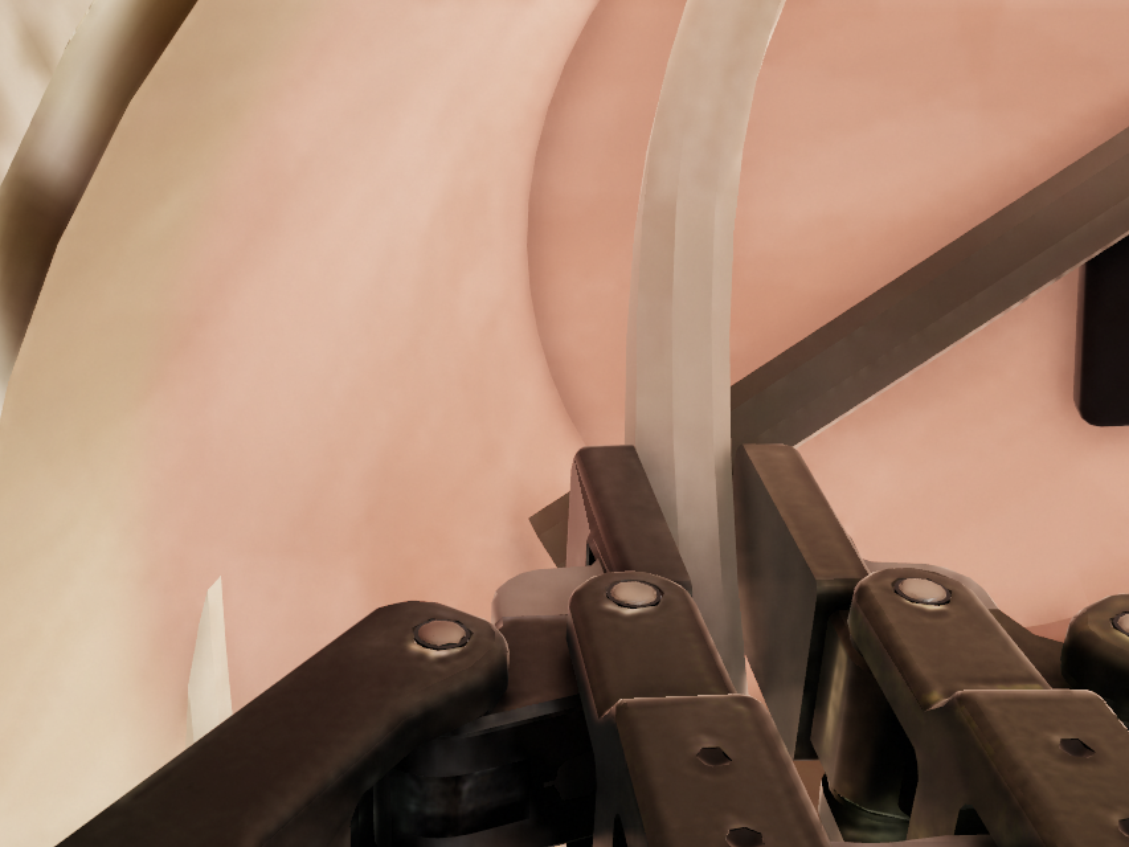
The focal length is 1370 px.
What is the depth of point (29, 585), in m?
0.112
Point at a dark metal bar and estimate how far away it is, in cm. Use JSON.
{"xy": [984, 254], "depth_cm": 22.9}
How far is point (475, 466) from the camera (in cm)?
24.0
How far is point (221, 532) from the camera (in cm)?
15.1
